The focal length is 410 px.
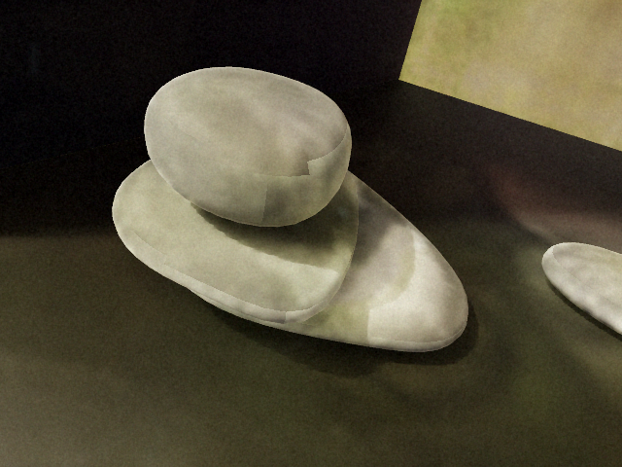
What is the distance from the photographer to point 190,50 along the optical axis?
0.532ft

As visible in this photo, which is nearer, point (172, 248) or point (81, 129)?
point (172, 248)

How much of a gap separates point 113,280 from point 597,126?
0.369 m

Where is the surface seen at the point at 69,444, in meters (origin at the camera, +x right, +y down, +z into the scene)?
(-0.038, 0.033, 0.064)

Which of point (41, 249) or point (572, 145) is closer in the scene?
point (41, 249)

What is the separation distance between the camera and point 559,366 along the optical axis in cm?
9.8

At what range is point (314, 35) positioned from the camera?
22.9 centimetres

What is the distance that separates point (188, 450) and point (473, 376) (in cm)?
6.1

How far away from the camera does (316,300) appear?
0.070 meters

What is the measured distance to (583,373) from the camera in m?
0.097

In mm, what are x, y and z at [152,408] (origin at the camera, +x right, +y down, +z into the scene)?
(-28, 30, 71)

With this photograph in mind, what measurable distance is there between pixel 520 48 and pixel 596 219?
213 mm

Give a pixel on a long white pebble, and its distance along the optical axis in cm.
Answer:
(582, 275), 11.2 cm

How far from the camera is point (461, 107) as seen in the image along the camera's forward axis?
0.321m

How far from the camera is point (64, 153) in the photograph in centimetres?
13.8

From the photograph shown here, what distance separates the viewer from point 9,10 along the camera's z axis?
10.8cm

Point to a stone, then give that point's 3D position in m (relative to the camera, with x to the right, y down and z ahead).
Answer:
(265, 123), at (-0.007, -0.018, 0.067)

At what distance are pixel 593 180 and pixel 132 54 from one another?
0.240 metres

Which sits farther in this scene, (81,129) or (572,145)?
(572,145)
